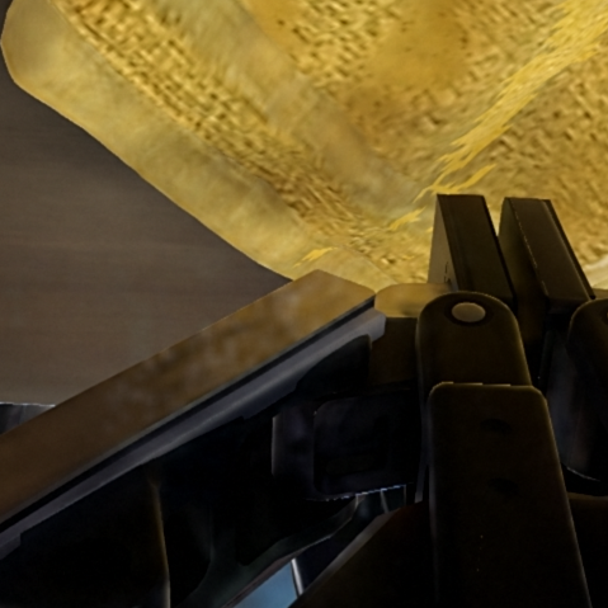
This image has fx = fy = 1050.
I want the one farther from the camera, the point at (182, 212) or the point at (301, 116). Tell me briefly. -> The point at (182, 212), I'd say.
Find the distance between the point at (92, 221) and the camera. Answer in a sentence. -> Its depth is about 28.1 cm.
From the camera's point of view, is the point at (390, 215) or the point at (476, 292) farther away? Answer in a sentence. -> My answer is the point at (390, 215).
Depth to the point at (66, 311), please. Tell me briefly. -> Around 30.9 cm.
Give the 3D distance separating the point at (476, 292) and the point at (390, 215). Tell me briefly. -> Straight line: 10.7 cm.
